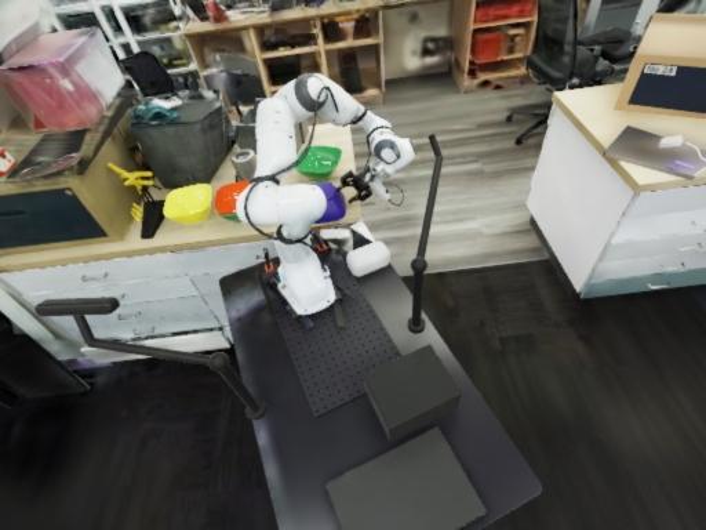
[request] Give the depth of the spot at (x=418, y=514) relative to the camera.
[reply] 3 ft
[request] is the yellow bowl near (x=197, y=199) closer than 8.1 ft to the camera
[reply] yes
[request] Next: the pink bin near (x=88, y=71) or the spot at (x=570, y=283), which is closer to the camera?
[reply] the pink bin near (x=88, y=71)
